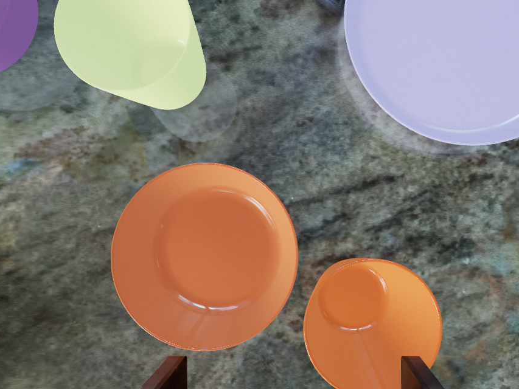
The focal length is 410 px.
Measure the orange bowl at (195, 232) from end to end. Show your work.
True span: about 12.2 cm
Edges: (204, 162), (204, 351)
Span in pixels = 351 - 162 = 189 px
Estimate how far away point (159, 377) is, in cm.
14.0
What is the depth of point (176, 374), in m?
0.147
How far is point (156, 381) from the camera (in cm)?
13.7
